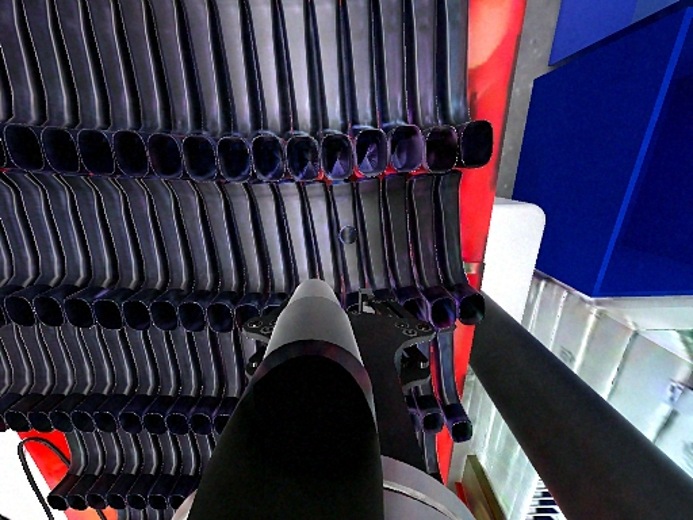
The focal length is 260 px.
The depth of point <234, 106> is 209 mm.
Measured in 3D, the distance from point <138, 213> to point <651, 469> is 552 mm.
Between point <635, 19> and point <149, 11>, the lens is nearest to point <149, 11>.
The camera sees point <651, 469> at a depth of 252 mm.
